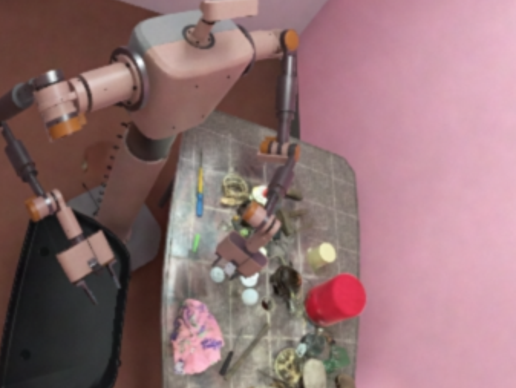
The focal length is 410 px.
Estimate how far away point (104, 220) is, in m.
1.747
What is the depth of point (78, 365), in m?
1.329
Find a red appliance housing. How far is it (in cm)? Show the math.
Position in the image: (348, 296)
Opposite edges: (308, 315), (364, 286)
Apparent size = sqrt((364 - 308)^2 + (315 - 286)^2) = 63 px
Actual size: about 22.8 cm
Distance = focal length * actual size / apparent size = 410 * 22.8 / 63 = 148.4 cm
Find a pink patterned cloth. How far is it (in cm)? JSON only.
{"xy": [198, 342], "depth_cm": 122.4}
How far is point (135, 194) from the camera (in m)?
1.514
